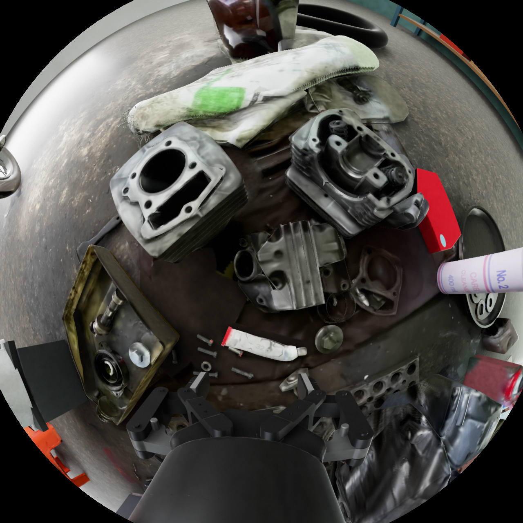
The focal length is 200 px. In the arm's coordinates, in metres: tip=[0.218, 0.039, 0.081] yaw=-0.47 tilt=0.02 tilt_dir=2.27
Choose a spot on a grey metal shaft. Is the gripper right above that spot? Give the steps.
Grey metal shaft: pixel (104, 321)
Going straight down, the gripper lands at: (256, 354)
Gap right in the picture: about -0.234 m
Gap up in the picture: about 0.032 m
Picture right, in the arm's axes = (cos(yaw), sin(yaw)) = (cos(-0.47), sin(-0.47)) = (0.892, -0.453)
Picture up, in the arm's axes = (-sin(yaw), cos(yaw)) = (0.453, 0.892)
Move = gap right * picture right + gap up * picture up = -0.234 * (0.892, -0.453) + 0.032 * (0.453, 0.892) = (-0.194, 0.135) m
Target = tip + move = (0.218, 0.039) + (-0.194, 0.135) = (0.024, 0.174) m
Length of the move = sqrt((-0.194)^2 + 0.135^2) = 0.236 m
Lined up (within 0.02 m)? 0.236 >= 0.02, so no
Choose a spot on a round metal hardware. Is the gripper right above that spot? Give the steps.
Round metal hardware: pixel (331, 343)
Going straight down, the gripper lands at: (256, 354)
Gap right in the picture: about 0.095 m
Gap up in the picture: about 0.019 m
Picture right, in the arm's axes = (cos(yaw), sin(yaw)) = (cos(-0.47), sin(-0.47)) = (0.892, -0.453)
Picture up, in the arm's axes = (-sin(yaw), cos(yaw)) = (0.453, 0.892)
Move = gap right * picture right + gap up * picture up = 0.095 * (0.892, -0.453) + 0.019 * (0.453, 0.892) = (0.093, -0.026) m
Target = tip + move = (0.218, 0.039) + (0.093, -0.026) = (0.311, 0.013) m
Length of the move = sqrt(0.093^2 + (-0.026)^2) = 0.097 m
Lined up (within 0.02 m)? 0.097 >= 0.02, so no
